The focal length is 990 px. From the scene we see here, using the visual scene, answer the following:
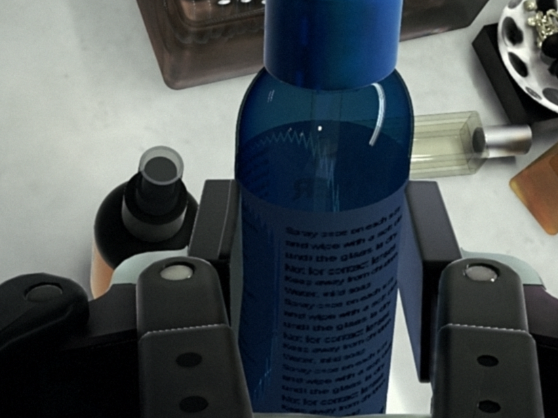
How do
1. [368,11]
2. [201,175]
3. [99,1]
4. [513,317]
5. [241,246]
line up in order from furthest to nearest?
[99,1], [201,175], [241,246], [368,11], [513,317]

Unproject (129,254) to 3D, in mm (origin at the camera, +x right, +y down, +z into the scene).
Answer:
(-64, 19, 424)

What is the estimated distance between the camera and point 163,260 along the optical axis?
0.147m

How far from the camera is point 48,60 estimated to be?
1.802ft

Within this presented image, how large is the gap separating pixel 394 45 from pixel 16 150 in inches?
15.32

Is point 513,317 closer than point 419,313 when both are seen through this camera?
Yes

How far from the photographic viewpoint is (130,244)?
1.389ft

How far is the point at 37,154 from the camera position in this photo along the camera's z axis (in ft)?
1.716

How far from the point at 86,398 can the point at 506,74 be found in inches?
19.01

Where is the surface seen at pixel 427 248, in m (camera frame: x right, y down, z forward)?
(0.024, 0.006, 0.157)

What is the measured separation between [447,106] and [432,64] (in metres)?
0.030

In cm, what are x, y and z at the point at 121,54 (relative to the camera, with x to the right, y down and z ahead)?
(-9.0, -8.8, 56.0)

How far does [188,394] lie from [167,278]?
0.036 metres

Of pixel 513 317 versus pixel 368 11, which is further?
pixel 368 11

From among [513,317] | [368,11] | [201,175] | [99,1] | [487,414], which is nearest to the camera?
[487,414]

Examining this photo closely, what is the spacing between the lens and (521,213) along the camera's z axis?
0.564 m

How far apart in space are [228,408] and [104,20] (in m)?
0.489

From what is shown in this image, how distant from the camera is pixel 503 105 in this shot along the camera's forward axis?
59.2 centimetres

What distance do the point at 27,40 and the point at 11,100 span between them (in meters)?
0.040

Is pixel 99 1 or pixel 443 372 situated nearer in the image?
pixel 443 372

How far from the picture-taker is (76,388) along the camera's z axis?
13.9 centimetres

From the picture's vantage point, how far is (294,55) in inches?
6.37

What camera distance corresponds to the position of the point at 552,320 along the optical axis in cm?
14.2
